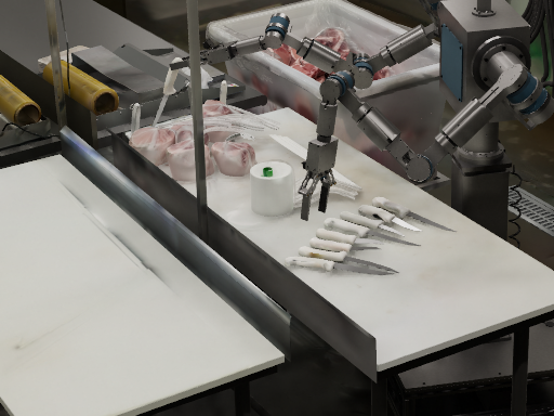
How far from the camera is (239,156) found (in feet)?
15.711

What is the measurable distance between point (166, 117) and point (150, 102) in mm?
72

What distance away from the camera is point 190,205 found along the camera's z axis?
4.560 meters

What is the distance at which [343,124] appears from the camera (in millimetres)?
5189

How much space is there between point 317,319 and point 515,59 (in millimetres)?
900

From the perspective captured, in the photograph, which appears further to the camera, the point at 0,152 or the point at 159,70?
the point at 159,70

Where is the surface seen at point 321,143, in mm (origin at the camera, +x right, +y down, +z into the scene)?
(118, -169, 4160)

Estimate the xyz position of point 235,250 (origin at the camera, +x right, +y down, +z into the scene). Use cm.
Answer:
(-11.5, 11.8, 437.0)

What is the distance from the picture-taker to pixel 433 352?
3.931 meters

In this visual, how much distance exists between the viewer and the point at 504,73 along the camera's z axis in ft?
13.666

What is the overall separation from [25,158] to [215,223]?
0.884 meters

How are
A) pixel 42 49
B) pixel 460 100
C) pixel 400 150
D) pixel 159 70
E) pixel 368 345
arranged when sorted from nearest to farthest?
pixel 368 345 < pixel 400 150 < pixel 460 100 < pixel 159 70 < pixel 42 49

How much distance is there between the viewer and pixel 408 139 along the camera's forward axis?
17.677ft

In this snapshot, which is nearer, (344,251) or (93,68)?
(344,251)

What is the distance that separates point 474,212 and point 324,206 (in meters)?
0.577

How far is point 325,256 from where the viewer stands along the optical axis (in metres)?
4.297

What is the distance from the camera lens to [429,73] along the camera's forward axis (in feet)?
17.220
